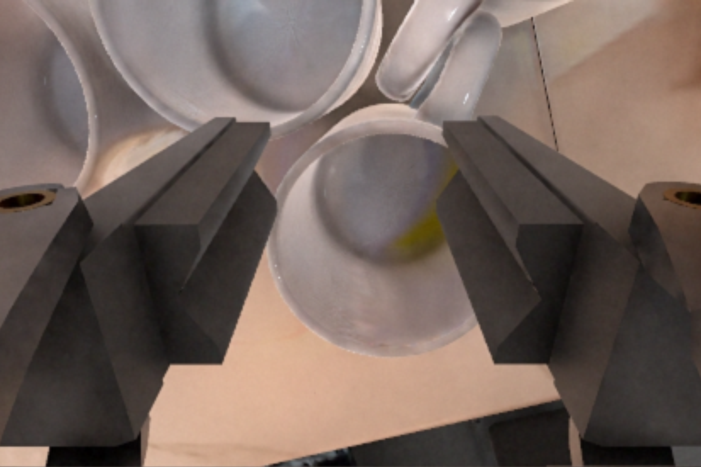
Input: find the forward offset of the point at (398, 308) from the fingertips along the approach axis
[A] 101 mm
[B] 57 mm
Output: [B] 57 mm
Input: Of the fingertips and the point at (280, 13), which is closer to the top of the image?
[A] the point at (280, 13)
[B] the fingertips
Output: [A] the point at (280, 13)
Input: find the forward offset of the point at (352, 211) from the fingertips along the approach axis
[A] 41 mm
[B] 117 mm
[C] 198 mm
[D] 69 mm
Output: [B] 117 mm
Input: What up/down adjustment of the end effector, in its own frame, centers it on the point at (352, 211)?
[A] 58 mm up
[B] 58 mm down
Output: [B] 58 mm down
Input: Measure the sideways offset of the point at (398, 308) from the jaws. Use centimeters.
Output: 1.7 cm to the right
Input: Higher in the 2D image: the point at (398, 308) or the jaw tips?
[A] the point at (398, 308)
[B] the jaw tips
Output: [B] the jaw tips
